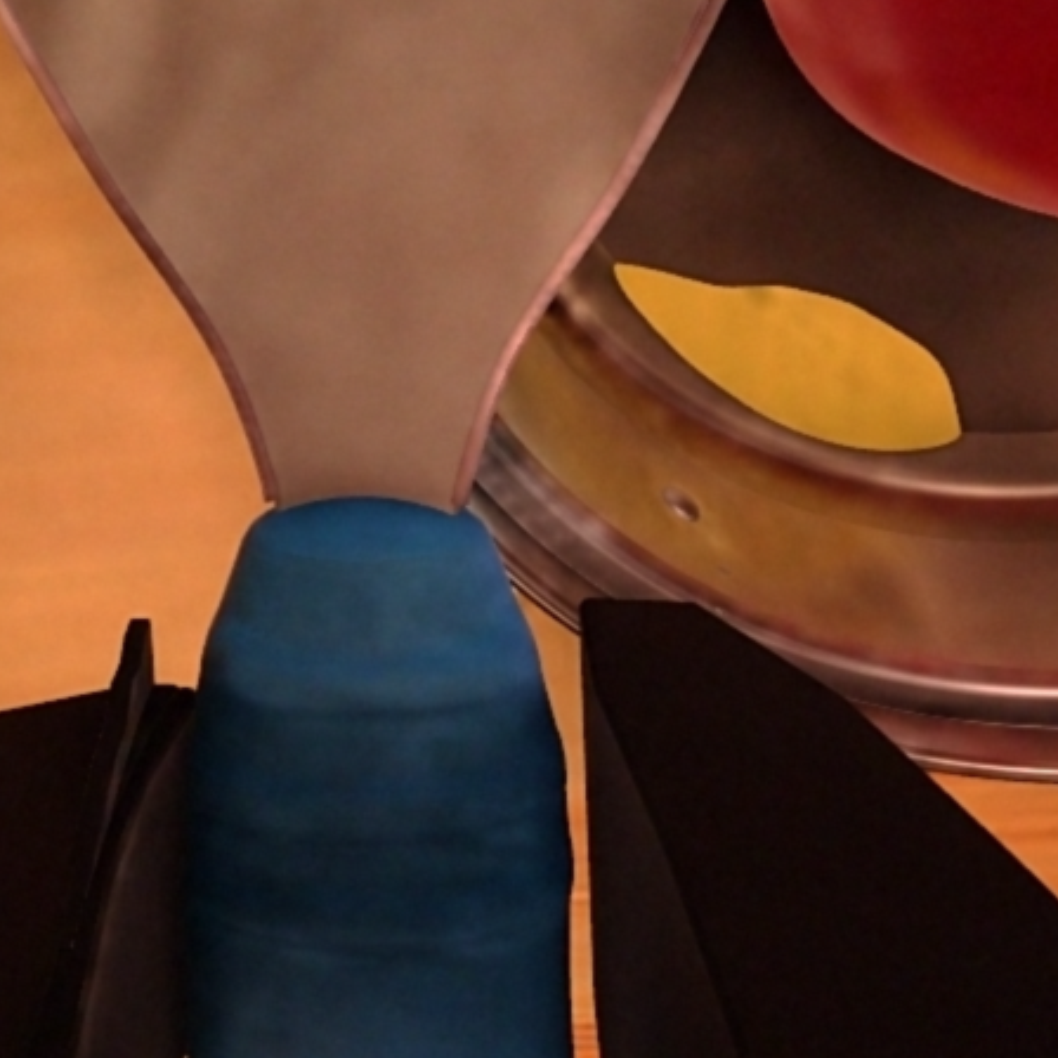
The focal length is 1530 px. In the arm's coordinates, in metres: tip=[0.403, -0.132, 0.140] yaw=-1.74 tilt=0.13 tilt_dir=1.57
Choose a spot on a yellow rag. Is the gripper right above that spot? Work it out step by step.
Yellow rag: pixel (851, 367)
Where the gripper would land: (452, 421)
Offset right in the image ≈ 0.030 m
Offset up in the image ≈ 0.006 m
Image right, in the arm's axes = (cos(yaw), sin(yaw)) = (cos(-1.74), sin(-1.74)) = (-0.168, -0.986)
Image up, in the arm's axes = (-sin(yaw), cos(yaw)) = (0.986, -0.168)
Move = offset right * image right + offset up * image up = 0.030 * (-0.168, -0.986) + 0.006 * (0.986, -0.168) = (0.001, -0.031) m
Goal = tip + move = (0.403, -0.132) + (0.001, -0.031) = (0.404, -0.163) m
Length of the move = sqrt(0.001^2 + (-0.031)^2) = 0.031 m
Lined up (within 0.02 m)? 0.031 >= 0.02, so no
